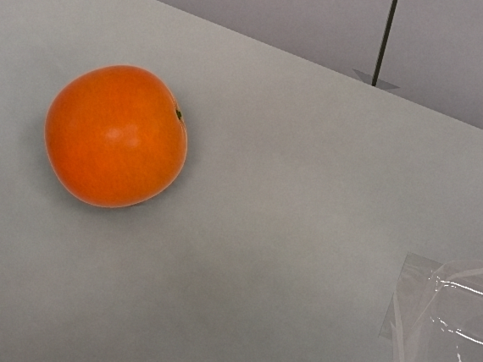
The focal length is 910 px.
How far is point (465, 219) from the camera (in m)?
0.529
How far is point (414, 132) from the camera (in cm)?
58.7
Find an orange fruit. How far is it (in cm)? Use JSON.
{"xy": [97, 144], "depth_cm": 46.4}
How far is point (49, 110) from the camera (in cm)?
48.9
